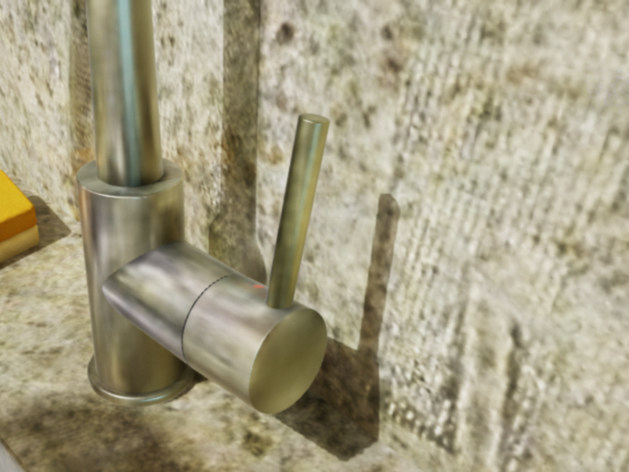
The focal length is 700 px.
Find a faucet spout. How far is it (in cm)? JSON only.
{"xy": [138, 92], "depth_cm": 26.1}
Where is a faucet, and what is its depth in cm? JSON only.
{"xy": [123, 230], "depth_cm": 27.8}
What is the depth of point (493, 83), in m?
0.217
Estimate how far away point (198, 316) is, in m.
0.259
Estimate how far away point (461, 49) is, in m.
0.221
